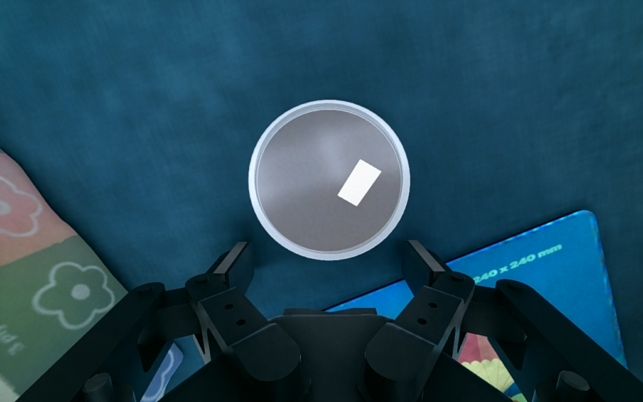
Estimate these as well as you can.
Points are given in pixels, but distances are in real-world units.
1. Could you work out the distance between the point at <41, 320> and the point at <502, 338>?
Approx. 19.5 centimetres
2. I'd like to know which is nearer the camera: the point at <441, 360> or the point at <525, 249>.
The point at <441, 360>
3. which is deeper the point at <555, 354> or the point at <41, 320>
The point at <41, 320>
4. Camera-to-point at <545, 345> range?
Approx. 7.0 centimetres
5. The point at <513, 389> is how far from the camera?
Approx. 17.1 centimetres
6. How far away does the point at <502, 338> sit from the point where this was shot?
Approx. 9.4 centimetres
7. Please give distance of the point at <545, 345> from the point at <555, 354>.
Approx. 0.4 centimetres
